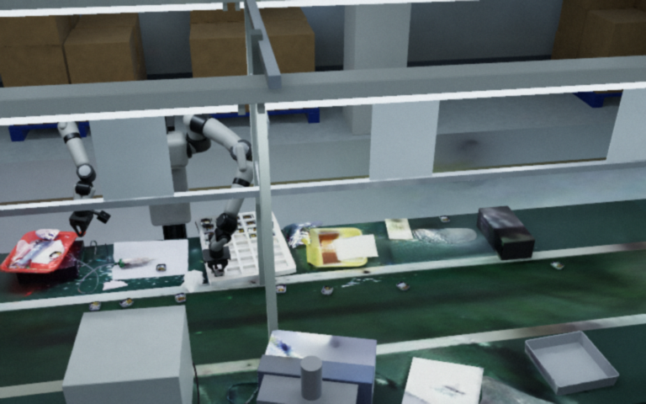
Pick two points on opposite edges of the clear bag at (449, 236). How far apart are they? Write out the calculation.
Actual span ≈ 27.2 cm
Opposite edges: (414, 236), (476, 236)
Apparent span = 476 - 414 = 62 px
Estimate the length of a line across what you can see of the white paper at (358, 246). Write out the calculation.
Actual span ≈ 17.3 cm
Opposite edges: (334, 249), (375, 245)
Apparent span = √((375 - 334)² + (249 - 245)²) = 41 px
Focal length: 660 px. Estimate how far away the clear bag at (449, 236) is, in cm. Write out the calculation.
Distance from the camera = focal length × actual span / apparent span = 660 × 27.2 / 62 = 289.5 cm
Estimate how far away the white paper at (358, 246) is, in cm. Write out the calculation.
Distance from the camera = focal length × actual span / apparent span = 660 × 17.3 / 41 = 278.5 cm
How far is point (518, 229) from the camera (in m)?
2.760
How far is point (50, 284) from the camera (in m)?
2.568
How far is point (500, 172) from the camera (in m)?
2.230
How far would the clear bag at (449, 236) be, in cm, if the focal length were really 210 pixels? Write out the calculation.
Distance from the camera = focal length × actual span / apparent span = 210 × 27.2 / 62 = 92.1 cm
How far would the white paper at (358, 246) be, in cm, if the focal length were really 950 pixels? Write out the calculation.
Distance from the camera = focal length × actual span / apparent span = 950 × 17.3 / 41 = 400.9 cm
